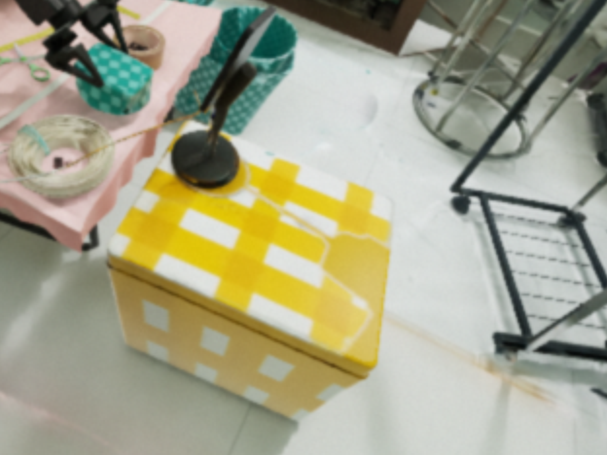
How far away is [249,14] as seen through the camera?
1.174 m

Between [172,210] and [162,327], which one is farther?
[162,327]

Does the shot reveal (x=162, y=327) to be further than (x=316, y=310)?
Yes

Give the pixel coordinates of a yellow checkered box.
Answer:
(232,267)

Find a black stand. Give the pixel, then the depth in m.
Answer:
(197, 162), 0.679 m

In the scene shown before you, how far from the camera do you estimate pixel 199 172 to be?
0.670 m

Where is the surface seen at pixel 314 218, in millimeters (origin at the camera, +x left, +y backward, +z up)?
(-11, -701, 17)

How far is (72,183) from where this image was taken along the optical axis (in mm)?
631

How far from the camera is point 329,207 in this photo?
0.722 metres

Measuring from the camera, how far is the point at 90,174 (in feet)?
2.111

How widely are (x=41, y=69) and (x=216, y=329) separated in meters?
0.572

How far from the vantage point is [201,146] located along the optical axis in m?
0.698

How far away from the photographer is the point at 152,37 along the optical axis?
855mm

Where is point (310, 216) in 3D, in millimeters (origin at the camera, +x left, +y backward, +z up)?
(-5, -701, 20)

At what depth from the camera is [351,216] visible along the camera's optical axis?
722 mm

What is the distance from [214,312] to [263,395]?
27.4 cm

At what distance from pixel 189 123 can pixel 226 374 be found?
426 mm

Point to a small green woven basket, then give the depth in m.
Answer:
[119,78], 0.696 m

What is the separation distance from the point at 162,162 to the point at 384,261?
1.194ft
